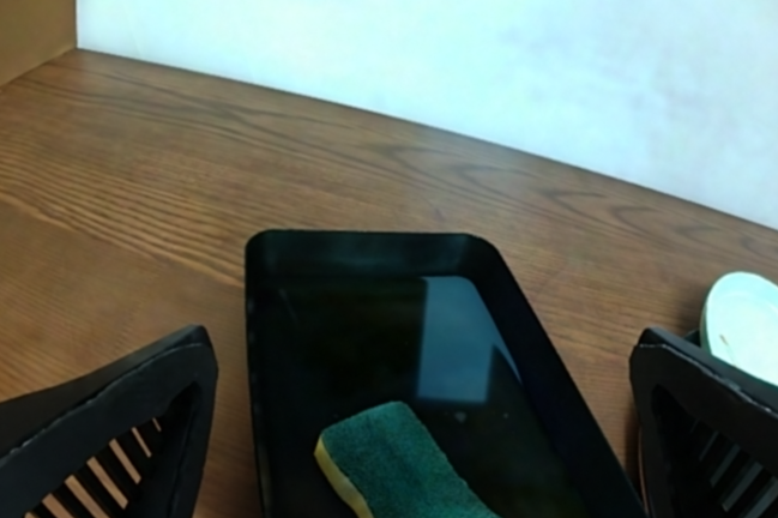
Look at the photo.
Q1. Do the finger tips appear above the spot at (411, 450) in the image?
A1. Yes.

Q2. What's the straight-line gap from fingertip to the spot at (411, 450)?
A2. The spot at (411, 450) sits 6.1 inches from the gripper's fingertips.

